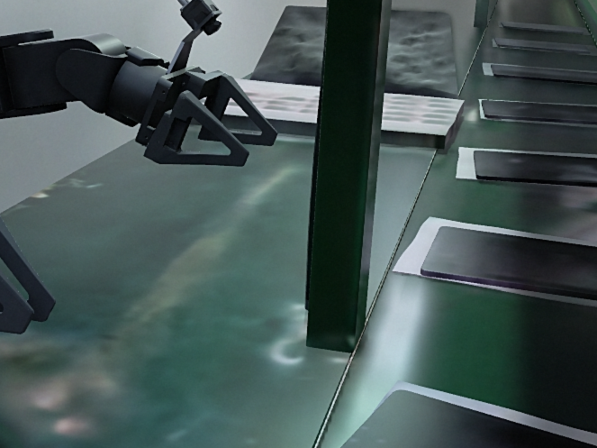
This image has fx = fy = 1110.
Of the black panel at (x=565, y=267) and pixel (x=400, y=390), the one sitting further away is the black panel at (x=565, y=267).
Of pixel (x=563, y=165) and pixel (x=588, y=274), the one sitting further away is pixel (x=563, y=165).
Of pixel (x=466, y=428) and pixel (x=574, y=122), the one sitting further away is pixel (x=574, y=122).
